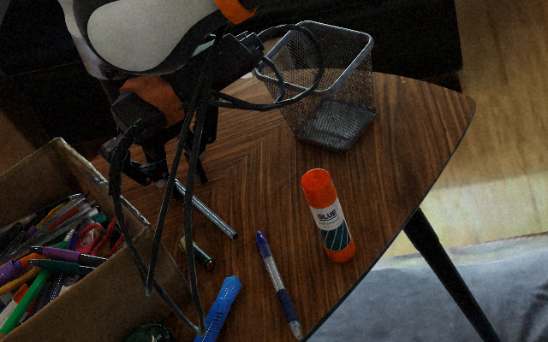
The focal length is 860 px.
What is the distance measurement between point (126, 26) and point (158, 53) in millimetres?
33

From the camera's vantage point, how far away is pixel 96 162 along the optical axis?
102.5 centimetres

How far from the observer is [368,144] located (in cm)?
91.8

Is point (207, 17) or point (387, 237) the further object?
point (387, 237)

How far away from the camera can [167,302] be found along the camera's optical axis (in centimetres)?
70.6

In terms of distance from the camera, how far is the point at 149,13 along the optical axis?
0.622 metres

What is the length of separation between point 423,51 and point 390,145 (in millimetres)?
1411

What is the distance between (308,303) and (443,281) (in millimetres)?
328

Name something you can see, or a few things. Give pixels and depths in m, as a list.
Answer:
- purple pen [97, 261]: 0.826 m
- grey mesh cup [356, 120]: 0.945 m
- blue pen [294, 323]: 0.770 m
- glue stick [337, 238]: 0.793 m

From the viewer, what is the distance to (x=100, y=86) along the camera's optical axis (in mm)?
2363

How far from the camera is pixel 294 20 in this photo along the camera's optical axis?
2.195 metres

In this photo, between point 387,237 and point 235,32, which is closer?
point 387,237

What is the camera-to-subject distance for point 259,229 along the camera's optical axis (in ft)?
2.876

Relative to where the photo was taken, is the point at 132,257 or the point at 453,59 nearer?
the point at 132,257

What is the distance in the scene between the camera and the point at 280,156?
3.096 feet

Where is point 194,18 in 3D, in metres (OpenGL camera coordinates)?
(-0.058, 0.111, -0.625)

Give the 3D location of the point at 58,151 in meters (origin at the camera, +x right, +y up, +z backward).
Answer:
(-0.227, 0.020, -0.903)

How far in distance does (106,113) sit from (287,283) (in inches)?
67.34
